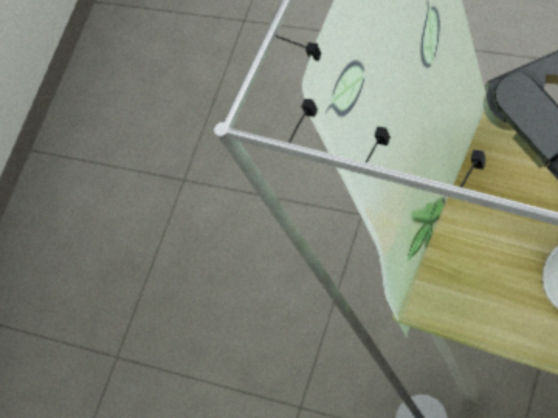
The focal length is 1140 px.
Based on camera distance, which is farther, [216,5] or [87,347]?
[216,5]

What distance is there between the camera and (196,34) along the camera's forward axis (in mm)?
3843

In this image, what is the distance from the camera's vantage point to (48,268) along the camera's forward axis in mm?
3624

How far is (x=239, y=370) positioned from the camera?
330.1cm

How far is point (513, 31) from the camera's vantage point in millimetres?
3507

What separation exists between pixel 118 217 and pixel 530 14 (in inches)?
56.22

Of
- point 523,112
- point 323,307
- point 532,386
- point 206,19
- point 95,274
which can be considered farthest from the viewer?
point 206,19

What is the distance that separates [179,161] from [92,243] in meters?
0.38

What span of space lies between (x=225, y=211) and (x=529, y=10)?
3.666ft

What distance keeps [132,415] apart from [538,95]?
1762 millimetres

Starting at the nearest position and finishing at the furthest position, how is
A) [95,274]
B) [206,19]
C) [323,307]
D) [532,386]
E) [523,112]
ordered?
[523,112] < [532,386] < [323,307] < [95,274] < [206,19]

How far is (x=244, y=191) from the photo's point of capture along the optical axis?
3.54 metres

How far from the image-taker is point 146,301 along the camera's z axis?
347.8 cm

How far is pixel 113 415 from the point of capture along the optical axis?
3.35 metres

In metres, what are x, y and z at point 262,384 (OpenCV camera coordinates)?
(-0.047, 0.501, 3.264)

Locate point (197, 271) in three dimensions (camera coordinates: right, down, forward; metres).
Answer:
(-0.247, 0.191, 3.471)

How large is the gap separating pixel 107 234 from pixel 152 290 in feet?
0.86

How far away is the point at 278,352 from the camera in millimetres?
3291

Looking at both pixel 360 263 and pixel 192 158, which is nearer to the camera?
pixel 360 263

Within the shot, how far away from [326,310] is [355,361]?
0.18m

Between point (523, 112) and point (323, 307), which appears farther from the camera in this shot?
point (323, 307)

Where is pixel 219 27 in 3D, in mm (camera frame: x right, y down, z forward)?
(-200, -612, 3828)

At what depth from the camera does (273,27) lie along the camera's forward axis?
1.67m
